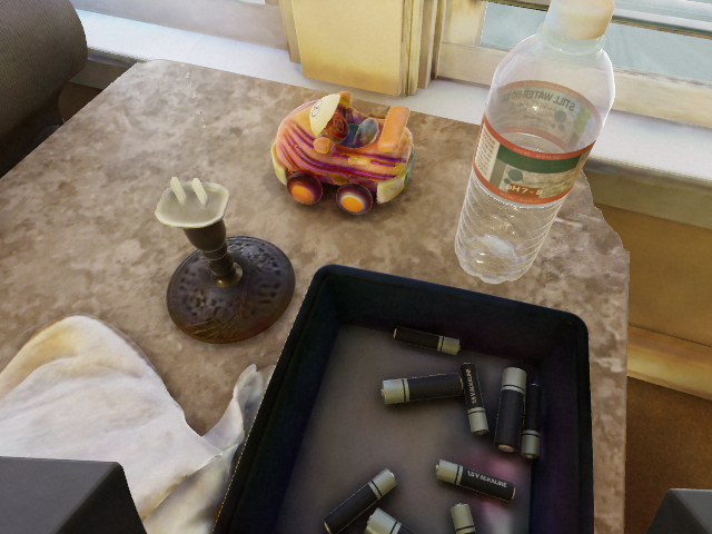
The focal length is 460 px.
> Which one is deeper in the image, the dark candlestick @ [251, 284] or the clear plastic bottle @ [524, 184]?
The dark candlestick.
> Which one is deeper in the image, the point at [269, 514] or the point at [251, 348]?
The point at [251, 348].
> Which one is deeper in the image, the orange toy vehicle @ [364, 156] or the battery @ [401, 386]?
The orange toy vehicle.
